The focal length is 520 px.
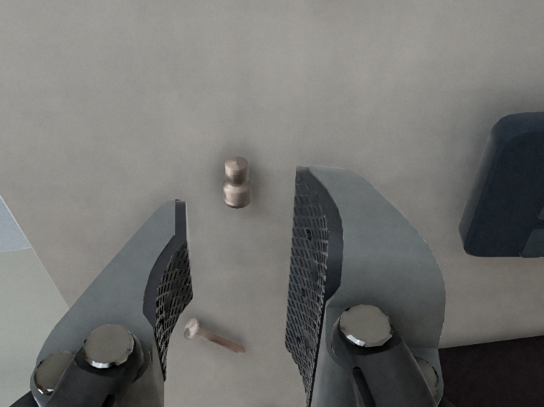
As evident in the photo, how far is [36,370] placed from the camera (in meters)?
0.09

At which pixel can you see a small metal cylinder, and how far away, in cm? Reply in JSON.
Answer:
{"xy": [236, 189], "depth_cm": 13.8}

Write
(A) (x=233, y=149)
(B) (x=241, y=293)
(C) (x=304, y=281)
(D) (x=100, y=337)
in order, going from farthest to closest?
1. (B) (x=241, y=293)
2. (A) (x=233, y=149)
3. (C) (x=304, y=281)
4. (D) (x=100, y=337)

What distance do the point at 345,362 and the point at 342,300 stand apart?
0.48 inches

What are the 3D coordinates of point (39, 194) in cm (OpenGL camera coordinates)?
(-6.8, 0.3, -14.9)

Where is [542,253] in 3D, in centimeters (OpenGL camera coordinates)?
(6.9, -1.3, -13.6)

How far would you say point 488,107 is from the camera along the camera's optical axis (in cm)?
13.3

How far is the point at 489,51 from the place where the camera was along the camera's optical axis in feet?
0.40

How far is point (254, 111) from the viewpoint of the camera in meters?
0.13

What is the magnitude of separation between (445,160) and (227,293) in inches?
3.36

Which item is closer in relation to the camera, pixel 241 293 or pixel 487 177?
pixel 487 177

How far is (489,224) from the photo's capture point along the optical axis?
13.1 centimetres

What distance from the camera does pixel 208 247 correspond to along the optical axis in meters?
0.17

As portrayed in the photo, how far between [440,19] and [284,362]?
5.81 inches

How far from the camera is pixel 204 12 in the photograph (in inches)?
4.47

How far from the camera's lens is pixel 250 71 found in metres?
0.12

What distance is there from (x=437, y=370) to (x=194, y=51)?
8.4cm

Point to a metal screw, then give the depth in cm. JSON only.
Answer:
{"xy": [192, 332], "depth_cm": 18.6}

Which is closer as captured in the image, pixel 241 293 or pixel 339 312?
pixel 339 312
